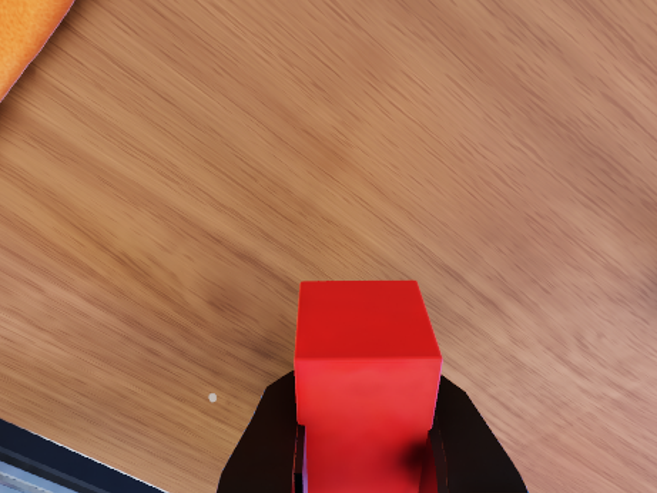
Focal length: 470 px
Which is nearer to the camera, would you say: point <157, 386> or point <44, 254>? Return JSON.
Answer:
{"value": "point <44, 254>"}
Compute the norm of the vector from point <44, 254> to point <157, 386>. (Unit: mm) Return JSON.
Answer:
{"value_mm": 71}
Is point <640, 325> more in the foreground than point <647, 187>? Return JSON.
Answer:
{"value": false}
